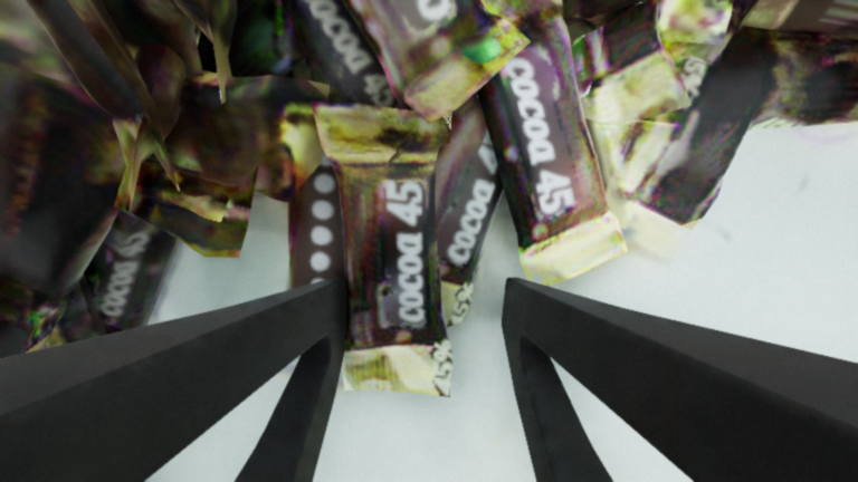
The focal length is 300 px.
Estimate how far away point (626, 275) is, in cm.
8.0
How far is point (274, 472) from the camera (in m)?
0.048
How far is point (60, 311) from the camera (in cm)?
6.2
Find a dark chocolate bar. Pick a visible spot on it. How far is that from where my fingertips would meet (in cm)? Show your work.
Where the fingertips would meet: pixel (425, 301), depth ≈ 7.6 cm
Dark chocolate bar: pixel (396, 321), depth ≈ 7.0 cm
Forward = object depth - fingertip depth = 7.0 - 7.6 = -0.6 cm
Right of the fingertips ≈ -0.7 cm
Down from the fingertips ≈ 0.4 cm
Straight-line distance = √(forward² + right² + down²) = √((-0.6)² + (-0.7)² + 0.4²) = 1.0 cm
